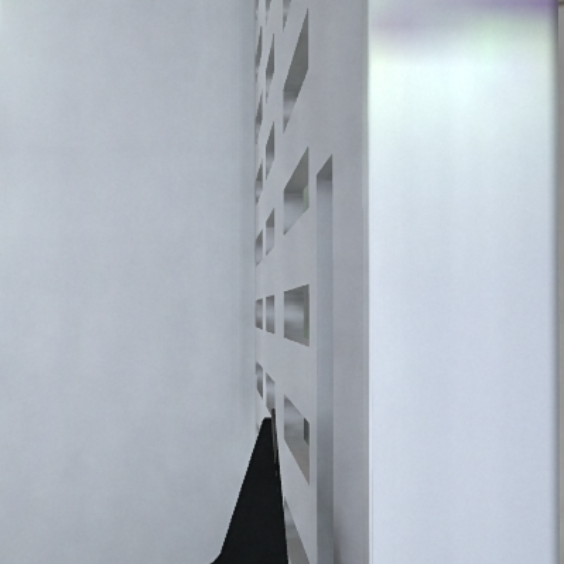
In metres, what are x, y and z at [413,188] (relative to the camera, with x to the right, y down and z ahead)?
(0.011, -0.008, 0.088)

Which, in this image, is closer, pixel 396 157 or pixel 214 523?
pixel 396 157

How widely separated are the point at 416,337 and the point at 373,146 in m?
0.02

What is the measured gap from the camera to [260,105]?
0.34m

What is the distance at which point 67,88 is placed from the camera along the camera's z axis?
37.2 centimetres

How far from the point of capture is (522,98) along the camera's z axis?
8.9 cm

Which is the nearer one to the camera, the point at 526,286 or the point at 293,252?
the point at 526,286

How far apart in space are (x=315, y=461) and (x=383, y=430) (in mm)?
62

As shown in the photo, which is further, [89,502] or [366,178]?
[89,502]

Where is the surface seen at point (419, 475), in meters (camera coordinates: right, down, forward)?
(0.011, 0.016, 0.087)

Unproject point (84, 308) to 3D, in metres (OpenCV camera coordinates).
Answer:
(-0.068, 0.009, 0.371)

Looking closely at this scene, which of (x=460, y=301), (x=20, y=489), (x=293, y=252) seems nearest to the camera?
(x=460, y=301)

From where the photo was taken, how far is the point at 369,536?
0.09 m

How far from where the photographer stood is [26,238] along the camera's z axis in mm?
370

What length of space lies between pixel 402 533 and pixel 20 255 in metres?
0.30

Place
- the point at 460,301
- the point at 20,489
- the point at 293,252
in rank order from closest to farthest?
the point at 460,301 → the point at 293,252 → the point at 20,489

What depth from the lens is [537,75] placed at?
0.09 meters

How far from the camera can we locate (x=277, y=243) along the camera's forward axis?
0.24 meters

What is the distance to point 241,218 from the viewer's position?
375 mm

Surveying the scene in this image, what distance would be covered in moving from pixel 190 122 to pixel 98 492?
0.13 metres

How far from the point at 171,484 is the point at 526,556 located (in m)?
0.29

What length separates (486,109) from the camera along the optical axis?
89 millimetres

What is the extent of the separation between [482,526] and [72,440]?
0.975 ft
